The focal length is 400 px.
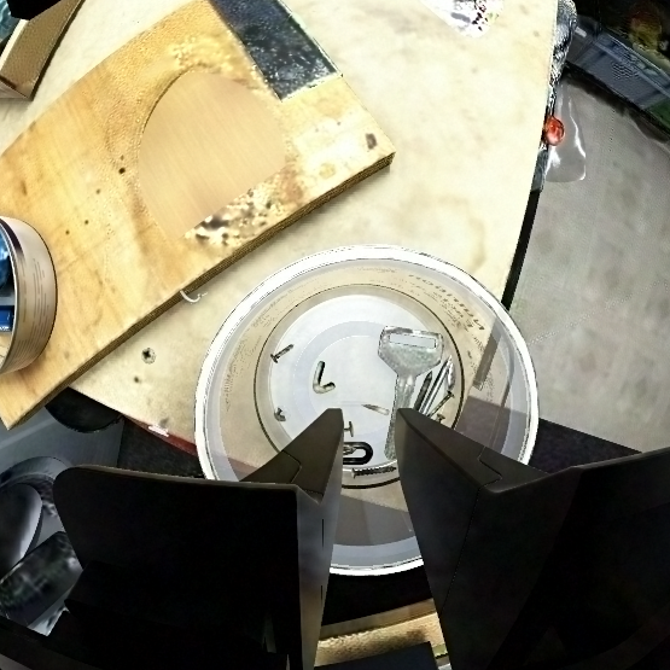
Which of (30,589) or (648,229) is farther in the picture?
(648,229)

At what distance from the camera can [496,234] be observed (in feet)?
0.596

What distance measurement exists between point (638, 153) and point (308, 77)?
5.054 feet

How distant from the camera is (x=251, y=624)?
0.108ft

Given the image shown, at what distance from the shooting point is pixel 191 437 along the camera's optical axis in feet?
0.626

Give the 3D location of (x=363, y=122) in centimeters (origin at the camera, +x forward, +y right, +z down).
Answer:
(15.8, 1.4, -9.4)

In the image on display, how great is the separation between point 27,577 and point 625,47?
1.929 m

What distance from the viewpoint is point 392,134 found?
17.6 cm

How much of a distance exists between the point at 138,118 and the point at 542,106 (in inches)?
8.39

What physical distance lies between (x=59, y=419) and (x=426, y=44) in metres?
0.836

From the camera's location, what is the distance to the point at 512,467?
0.208 ft

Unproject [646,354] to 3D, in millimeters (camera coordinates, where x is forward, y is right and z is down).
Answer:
(1125, 1124, 78)

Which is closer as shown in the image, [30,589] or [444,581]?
[444,581]

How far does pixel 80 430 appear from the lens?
65.1cm

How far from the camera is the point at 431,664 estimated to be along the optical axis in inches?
12.30

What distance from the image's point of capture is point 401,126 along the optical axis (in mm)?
176

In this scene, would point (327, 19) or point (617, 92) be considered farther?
point (617, 92)
